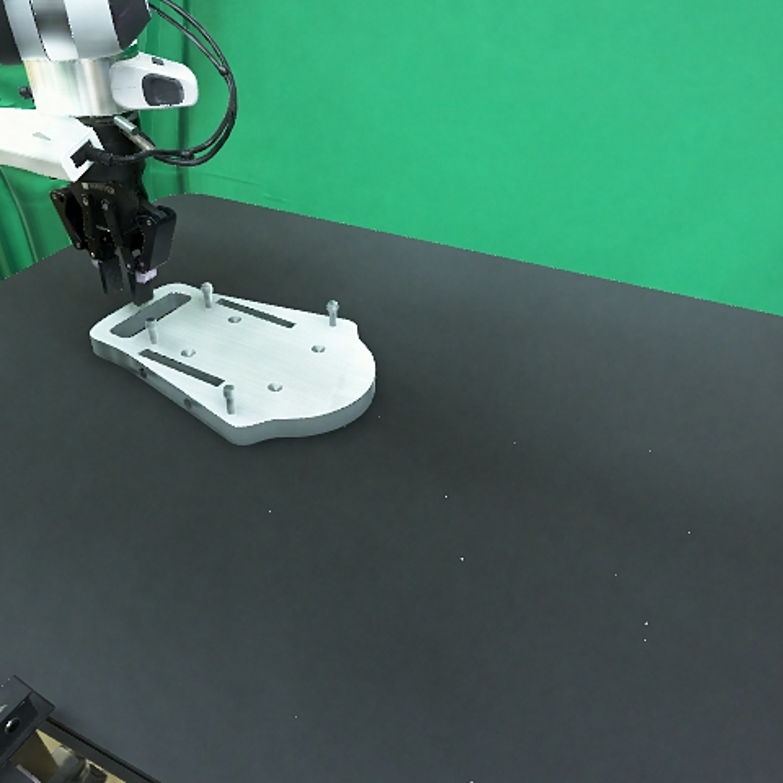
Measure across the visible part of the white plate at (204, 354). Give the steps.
Real size: about 27.4 cm
Edges: (93, 345), (374, 385)
Size in pixels = sqrt((374 - 93)^2 + (385 - 345)^2) = 284 px
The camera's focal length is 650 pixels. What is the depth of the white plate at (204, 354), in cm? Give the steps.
Depth = focal length * real size / size in pixels = 650 * 27.4 / 284 = 62.7 cm
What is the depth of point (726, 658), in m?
0.395
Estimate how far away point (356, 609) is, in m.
0.417
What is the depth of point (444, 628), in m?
0.407
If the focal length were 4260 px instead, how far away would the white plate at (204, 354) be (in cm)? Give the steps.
Depth = focal length * real size / size in pixels = 4260 * 27.4 / 284 = 411.0 cm
